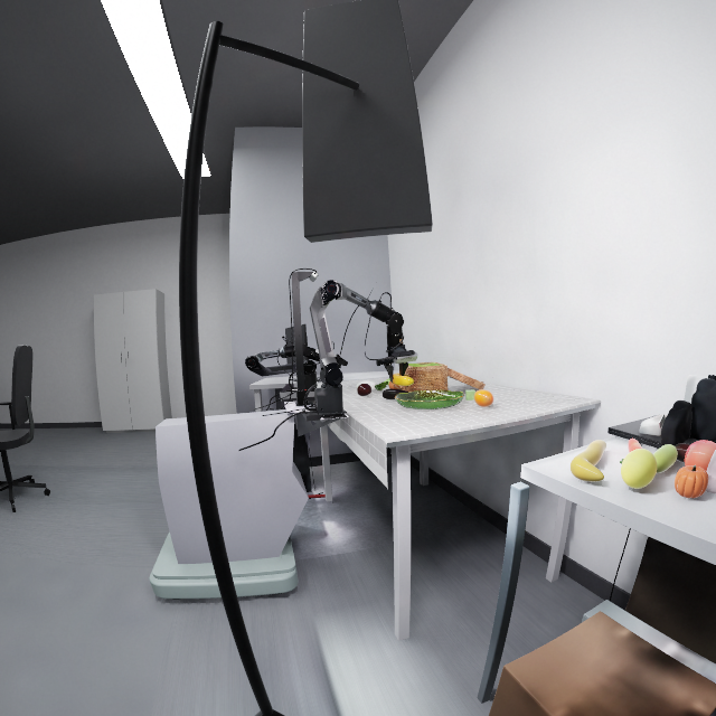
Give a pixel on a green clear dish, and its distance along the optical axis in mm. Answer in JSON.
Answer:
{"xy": [421, 397], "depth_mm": 1356}

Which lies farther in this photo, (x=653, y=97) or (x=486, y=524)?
(x=486, y=524)

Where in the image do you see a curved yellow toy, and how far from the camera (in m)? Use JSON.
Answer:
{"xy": [577, 467], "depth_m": 0.530}

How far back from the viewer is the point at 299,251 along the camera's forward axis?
2795mm

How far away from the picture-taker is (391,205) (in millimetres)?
494

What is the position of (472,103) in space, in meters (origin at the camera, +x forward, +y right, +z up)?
(1.567, 0.616, 1.366)

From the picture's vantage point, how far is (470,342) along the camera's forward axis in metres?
1.904

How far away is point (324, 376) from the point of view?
117.2 centimetres

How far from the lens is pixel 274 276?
9.028 feet

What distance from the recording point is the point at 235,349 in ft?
8.827

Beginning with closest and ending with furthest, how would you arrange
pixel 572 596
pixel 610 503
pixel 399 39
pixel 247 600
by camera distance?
pixel 610 503 → pixel 399 39 → pixel 572 596 → pixel 247 600

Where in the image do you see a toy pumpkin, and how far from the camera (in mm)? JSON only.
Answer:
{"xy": [697, 477], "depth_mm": 356}

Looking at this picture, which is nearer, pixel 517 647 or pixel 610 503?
pixel 610 503

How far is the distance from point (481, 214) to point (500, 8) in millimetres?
1162

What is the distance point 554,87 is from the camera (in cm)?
102.6

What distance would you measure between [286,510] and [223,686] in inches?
28.86

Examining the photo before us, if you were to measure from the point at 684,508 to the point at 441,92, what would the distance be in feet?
7.892

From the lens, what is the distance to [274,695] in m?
0.713

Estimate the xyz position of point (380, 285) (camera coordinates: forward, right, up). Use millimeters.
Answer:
(2981, 190, 596)

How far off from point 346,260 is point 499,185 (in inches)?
62.52
